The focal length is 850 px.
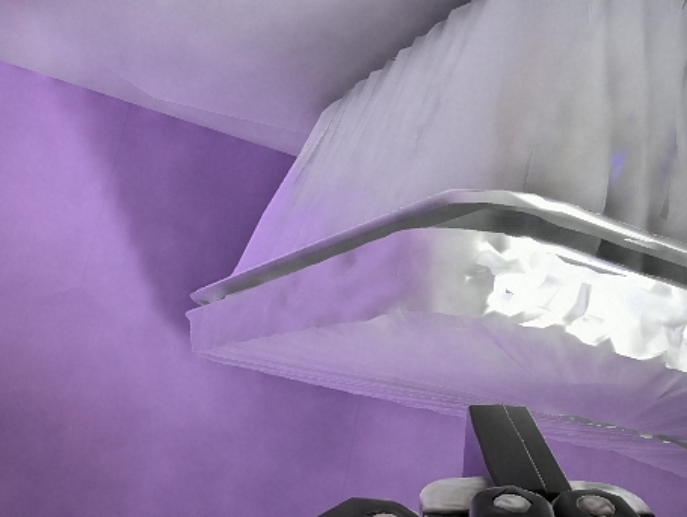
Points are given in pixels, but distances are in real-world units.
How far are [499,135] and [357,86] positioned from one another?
6.80 inches

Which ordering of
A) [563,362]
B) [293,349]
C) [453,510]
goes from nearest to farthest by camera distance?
[453,510] < [563,362] < [293,349]

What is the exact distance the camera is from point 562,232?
0.21 meters

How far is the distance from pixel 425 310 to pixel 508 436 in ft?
0.17

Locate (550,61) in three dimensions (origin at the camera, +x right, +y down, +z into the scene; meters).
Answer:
(0.056, -0.054, 0.232)

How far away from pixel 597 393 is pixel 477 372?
0.04 m

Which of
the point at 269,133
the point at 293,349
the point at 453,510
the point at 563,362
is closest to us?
the point at 453,510

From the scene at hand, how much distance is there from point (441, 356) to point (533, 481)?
11.7cm

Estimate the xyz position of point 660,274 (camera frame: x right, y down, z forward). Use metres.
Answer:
(0.082, 0.004, 0.220)

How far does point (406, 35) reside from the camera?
1.122 ft

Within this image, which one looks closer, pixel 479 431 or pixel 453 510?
pixel 453 510

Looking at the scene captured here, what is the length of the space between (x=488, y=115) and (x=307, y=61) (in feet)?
0.55

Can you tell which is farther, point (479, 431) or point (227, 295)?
point (227, 295)

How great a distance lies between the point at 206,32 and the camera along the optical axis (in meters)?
0.37

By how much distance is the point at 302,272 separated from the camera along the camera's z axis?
0.26 meters

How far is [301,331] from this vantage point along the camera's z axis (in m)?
0.27

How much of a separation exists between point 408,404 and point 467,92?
9.64 inches

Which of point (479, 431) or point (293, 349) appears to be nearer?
point (479, 431)

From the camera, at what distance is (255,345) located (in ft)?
1.08

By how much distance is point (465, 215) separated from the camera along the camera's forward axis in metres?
0.22

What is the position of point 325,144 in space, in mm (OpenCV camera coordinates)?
(-8, -52, 391)

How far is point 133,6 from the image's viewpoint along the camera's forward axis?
14.34 inches

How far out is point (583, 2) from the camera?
0.802 ft
